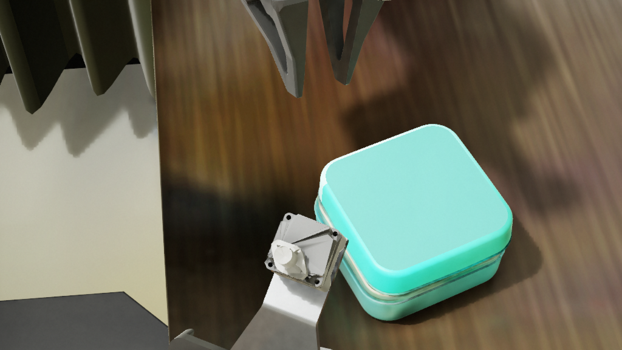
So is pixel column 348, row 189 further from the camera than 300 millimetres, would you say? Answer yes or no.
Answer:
Yes
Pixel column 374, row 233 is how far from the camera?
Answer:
About 668 millimetres
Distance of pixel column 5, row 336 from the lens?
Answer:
About 1259 millimetres
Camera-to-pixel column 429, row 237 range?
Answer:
About 665 millimetres
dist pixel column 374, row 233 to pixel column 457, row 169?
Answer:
About 71 millimetres
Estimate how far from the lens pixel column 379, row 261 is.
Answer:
About 655 millimetres
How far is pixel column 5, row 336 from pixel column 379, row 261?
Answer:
About 728 millimetres
